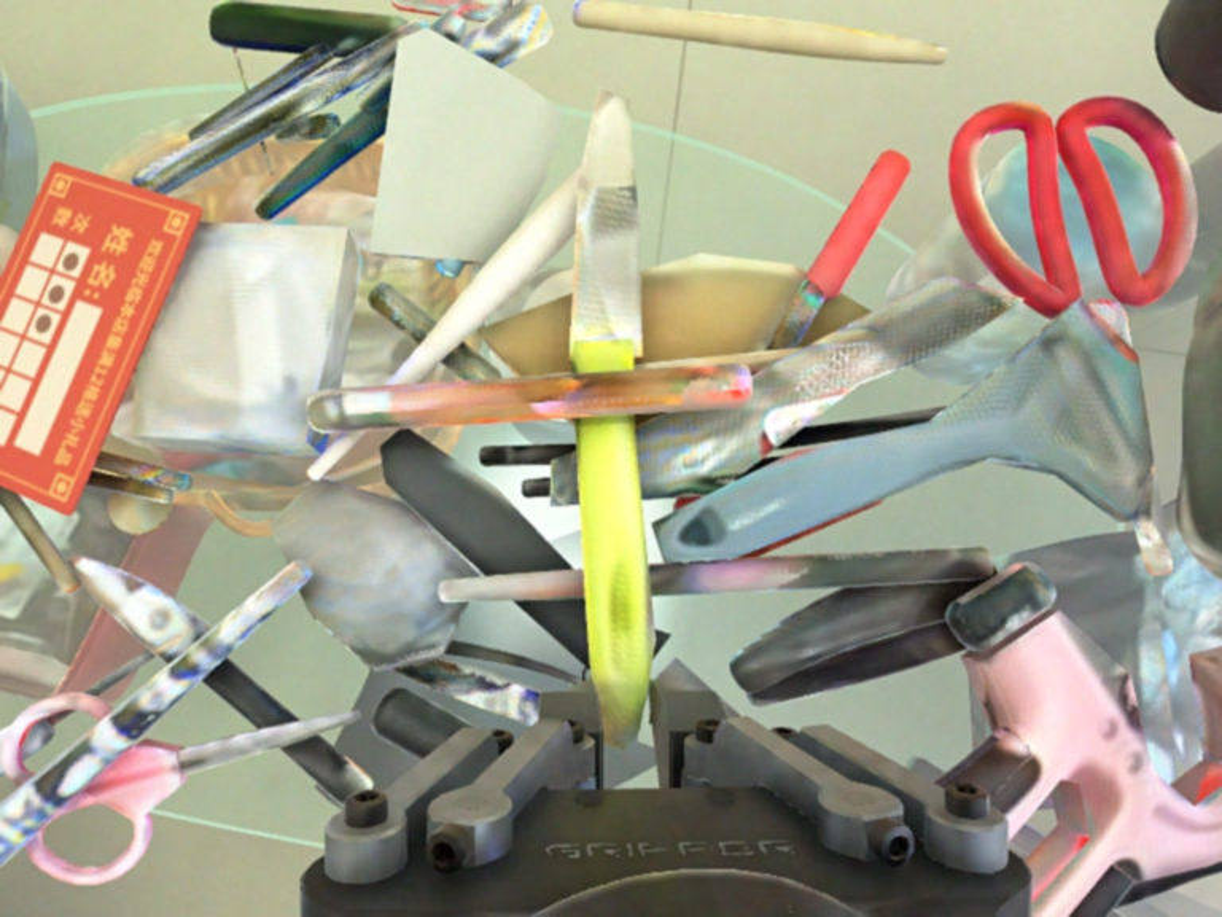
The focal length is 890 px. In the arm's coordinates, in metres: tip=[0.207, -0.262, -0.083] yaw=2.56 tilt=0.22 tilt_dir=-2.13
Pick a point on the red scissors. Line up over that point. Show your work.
Red scissors: pixel (1113, 269)
Spot straight below the gripper: (615, 686)
Offset right in the image ≈ 0.156 m
Offset up in the image ≈ 0.124 m
Image right, in the arm's axes = (cos(yaw), sin(yaw)) = (cos(2.56), sin(2.56)) = (-0.836, 0.549)
Image up, in the arm's axes = (-sin(yaw), cos(yaw)) = (-0.549, -0.836)
Move = offset right × image right + offset up × image up = 0.156 × (-0.836, 0.549) + 0.124 × (-0.549, -0.836) = (-0.198, -0.018) m
Target = tip + move = (0.207, -0.262) + (-0.198, -0.018) = (0.009, -0.280) m
Distance to move = √((-0.198)² + (-0.018)²) = 0.199 m
Lined up before the move (within 0.02 m)? 0.199 ≥ 0.02, so no
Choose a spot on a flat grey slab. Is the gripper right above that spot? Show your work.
Flat grey slab: pixel (376, 616)
Spot straight below the gripper: (615, 686)
Offset right in the image ≈ -0.065 m
Offset up in the image ≈ 0.019 m
Image right, in the arm's axes = (cos(yaw), sin(yaw)) = (cos(2.56), sin(2.56)) = (-0.836, 0.549)
Image up, in the arm's axes = (-sin(yaw), cos(yaw)) = (-0.549, -0.836)
Move = offset right × image right + offset up × image up = -0.065 × (-0.836, 0.549) + 0.019 × (-0.549, -0.836) = (0.044, -0.052) m
Target = tip + move = (0.207, -0.262) + (0.044, -0.052) = (0.251, -0.314) m
Distance to move = √(0.044² + (-0.052)²) = 0.068 m
Lined up (within 0.02 m)? 0.068 ≥ 0.02, so no
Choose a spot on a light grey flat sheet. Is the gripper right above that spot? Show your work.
Light grey flat sheet: pixel (427, 202)
Spot straight below the gripper: (615, 686)
Offset right in the image ≈ -0.055 m
Offset up in the image ≈ 0.141 m
Image right, in the arm's axes = (cos(yaw), sin(yaw)) = (cos(2.56), sin(2.56)) = (-0.836, 0.549)
Image up, in the arm's axes = (-sin(yaw), cos(yaw)) = (-0.549, -0.836)
Move = offset right × image right + offset up × image up = -0.055 × (-0.836, 0.549) + 0.141 × (-0.549, -0.836) = (-0.031, -0.148) m
Target = tip + move = (0.207, -0.262) + (-0.031, -0.148) = (0.176, -0.410) m
Distance to move = √((-0.031)² + (-0.148)²) = 0.151 m
Lined up (within 0.02 m)? 0.151 ≥ 0.02, so no
